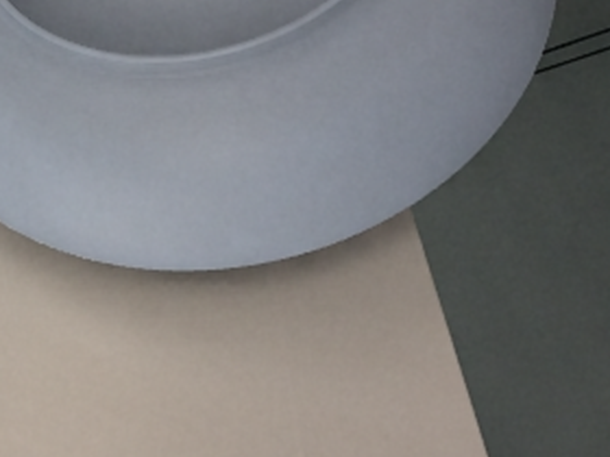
**Question:** What's the camera's distance to point x=371, y=38? In centimetres, please. Number only.
**Answer:** 13.9

**Question:** Give the depth of the light blue plate at x=147, y=9 relative to the camera. In centimetres, please. Number only.
**Answer:** 13.8

**Question:** Camera distance of point x=397, y=51? In centimetres, please. Number only.
**Answer:** 13.9

**Question:** I need to know which is nearer the camera, point x=59, y=186 or point x=591, y=181.
**Answer:** point x=59, y=186

**Question:** point x=266, y=318 or point x=565, y=33 nearer to camera
**Answer:** point x=266, y=318

**Question:** the depth at point x=569, y=155? In centimetres, please. Number only.
**Answer:** 112.8

**Question:** what's the real distance the light blue plate at x=147, y=9 to point x=59, y=186
In centimetres, please. Number only.
**Answer:** 4.8

**Question:** How far would I have to move to get from point x=371, y=38 to point x=266, y=318 in a straight line? In centimetres, please. Number only.
**Answer:** 7.3

